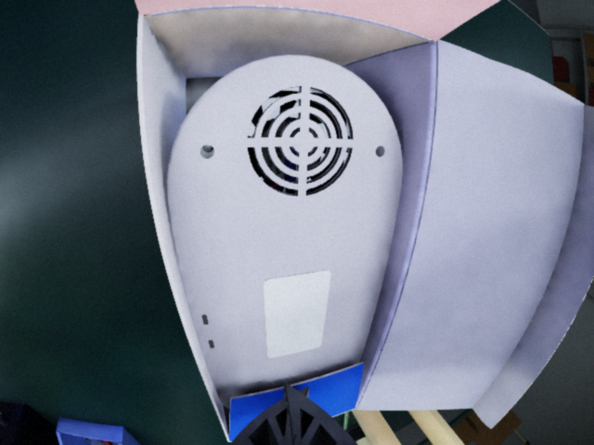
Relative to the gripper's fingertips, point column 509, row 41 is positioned 25.4 centimetres to the right, 28.0 centimetres up and 11.0 centimetres forward.
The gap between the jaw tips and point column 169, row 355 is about 15.2 centimetres.
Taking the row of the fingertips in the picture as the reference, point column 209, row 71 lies above it.
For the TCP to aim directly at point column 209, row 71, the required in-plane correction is 4.2 centimetres to the left and 14.4 centimetres up.
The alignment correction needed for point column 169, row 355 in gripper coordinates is 11.1 centimetres to the left and 5.3 centimetres down.
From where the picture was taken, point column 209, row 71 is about 10.6 centimetres away.
